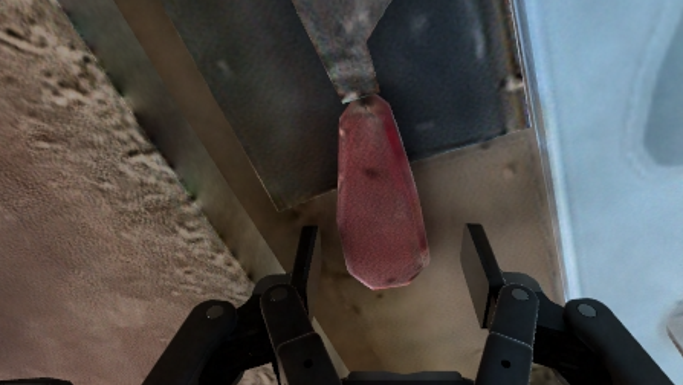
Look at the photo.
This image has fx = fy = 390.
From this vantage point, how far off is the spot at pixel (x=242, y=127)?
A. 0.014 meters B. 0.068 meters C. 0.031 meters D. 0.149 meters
D
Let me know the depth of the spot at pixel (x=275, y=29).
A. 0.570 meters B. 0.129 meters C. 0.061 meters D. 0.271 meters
B
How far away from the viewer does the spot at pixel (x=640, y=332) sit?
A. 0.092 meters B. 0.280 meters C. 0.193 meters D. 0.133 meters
C
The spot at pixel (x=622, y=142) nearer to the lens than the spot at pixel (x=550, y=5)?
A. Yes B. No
B
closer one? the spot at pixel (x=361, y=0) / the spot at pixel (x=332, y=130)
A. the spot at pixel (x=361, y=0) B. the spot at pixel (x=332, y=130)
A
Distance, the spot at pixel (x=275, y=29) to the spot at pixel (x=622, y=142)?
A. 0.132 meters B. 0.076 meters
A
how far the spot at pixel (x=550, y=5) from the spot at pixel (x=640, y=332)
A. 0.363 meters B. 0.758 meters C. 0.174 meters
C
